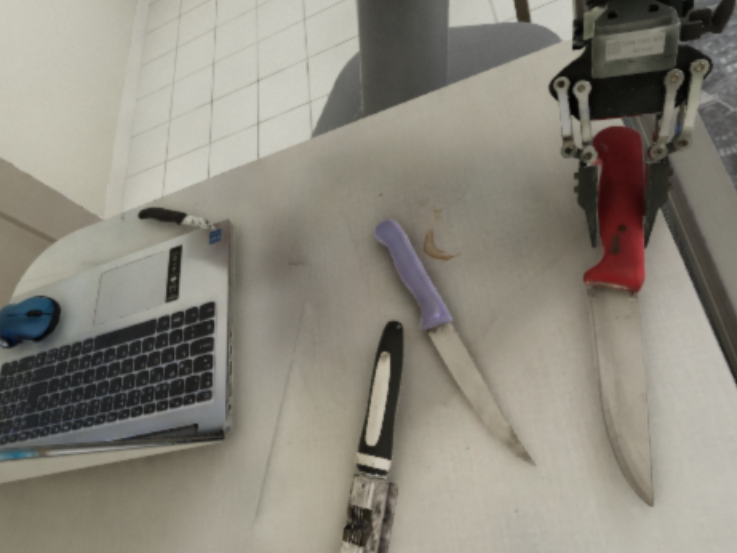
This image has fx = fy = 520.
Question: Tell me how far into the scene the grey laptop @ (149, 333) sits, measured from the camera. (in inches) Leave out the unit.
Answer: 21.4

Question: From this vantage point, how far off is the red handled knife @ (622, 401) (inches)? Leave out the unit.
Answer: 13.7

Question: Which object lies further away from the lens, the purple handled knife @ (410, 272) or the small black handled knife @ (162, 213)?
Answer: small black handled knife

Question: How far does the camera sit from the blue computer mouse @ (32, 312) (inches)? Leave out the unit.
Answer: 23.5

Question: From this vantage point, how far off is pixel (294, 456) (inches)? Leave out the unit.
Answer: 17.5

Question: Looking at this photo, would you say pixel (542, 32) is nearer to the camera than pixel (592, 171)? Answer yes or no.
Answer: No.

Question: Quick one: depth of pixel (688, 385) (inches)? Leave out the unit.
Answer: 14.4

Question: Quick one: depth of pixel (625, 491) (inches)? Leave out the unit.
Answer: 13.9

